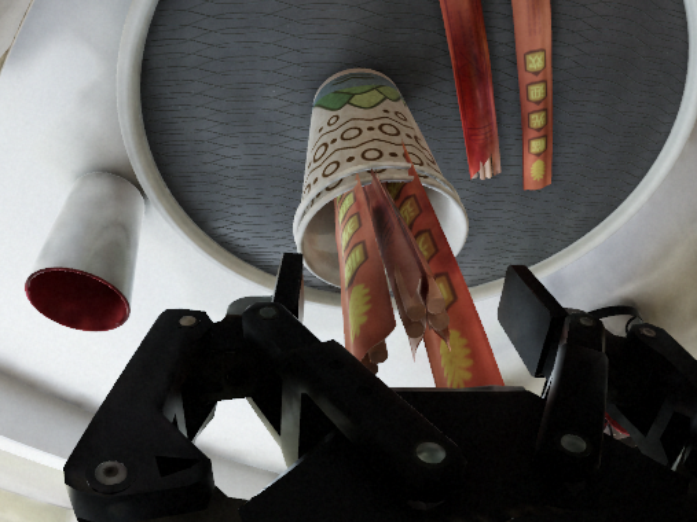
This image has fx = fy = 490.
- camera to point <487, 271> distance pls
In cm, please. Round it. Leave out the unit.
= 49
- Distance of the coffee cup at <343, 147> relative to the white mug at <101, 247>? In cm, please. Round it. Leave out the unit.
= 20
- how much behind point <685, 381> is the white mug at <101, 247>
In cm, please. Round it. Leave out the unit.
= 23
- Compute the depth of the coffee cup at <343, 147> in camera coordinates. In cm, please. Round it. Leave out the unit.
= 24
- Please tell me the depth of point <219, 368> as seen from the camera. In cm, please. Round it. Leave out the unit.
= 11
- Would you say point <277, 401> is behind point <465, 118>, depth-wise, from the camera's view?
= no
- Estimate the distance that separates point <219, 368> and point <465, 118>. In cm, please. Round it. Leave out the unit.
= 28
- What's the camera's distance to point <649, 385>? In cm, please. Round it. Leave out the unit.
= 12
